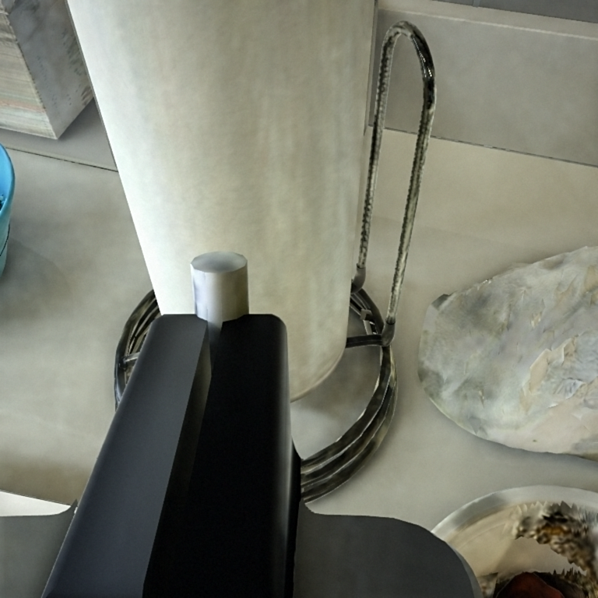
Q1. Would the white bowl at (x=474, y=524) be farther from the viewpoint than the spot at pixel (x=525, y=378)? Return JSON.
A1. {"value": false}

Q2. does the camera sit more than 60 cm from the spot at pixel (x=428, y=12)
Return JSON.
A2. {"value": false}

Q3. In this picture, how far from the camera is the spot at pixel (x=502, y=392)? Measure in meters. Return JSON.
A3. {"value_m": 0.355}

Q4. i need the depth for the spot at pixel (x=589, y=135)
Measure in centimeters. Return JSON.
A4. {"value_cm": 49.1}

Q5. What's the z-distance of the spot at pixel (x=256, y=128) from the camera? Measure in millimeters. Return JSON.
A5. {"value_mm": 200}

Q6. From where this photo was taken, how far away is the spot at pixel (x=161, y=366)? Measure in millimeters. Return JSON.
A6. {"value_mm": 59}

